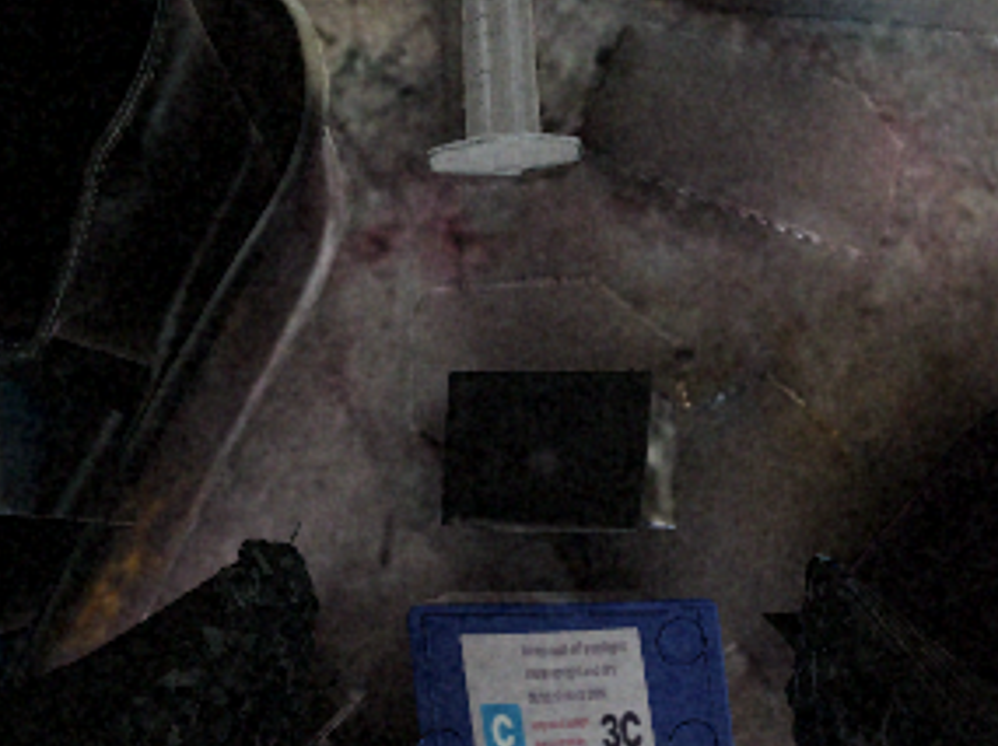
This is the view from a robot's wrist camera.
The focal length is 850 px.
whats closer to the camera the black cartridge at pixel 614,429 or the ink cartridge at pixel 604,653 ink cartridge
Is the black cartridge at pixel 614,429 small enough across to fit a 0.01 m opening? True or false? False
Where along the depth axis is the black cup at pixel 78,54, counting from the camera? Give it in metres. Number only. 0.138
